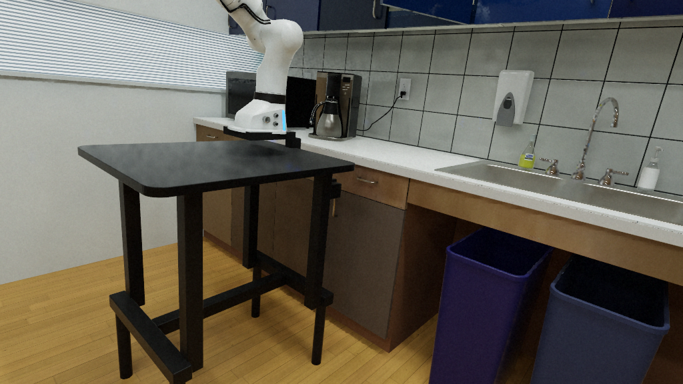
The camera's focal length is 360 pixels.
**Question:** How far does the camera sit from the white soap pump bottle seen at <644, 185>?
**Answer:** 1.34 metres

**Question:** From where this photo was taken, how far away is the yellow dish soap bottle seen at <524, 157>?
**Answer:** 1.60 metres

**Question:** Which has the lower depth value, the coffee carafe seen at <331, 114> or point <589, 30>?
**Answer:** point <589, 30>

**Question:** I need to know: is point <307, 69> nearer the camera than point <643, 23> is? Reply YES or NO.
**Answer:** NO

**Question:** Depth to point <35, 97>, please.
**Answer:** 1.83 metres

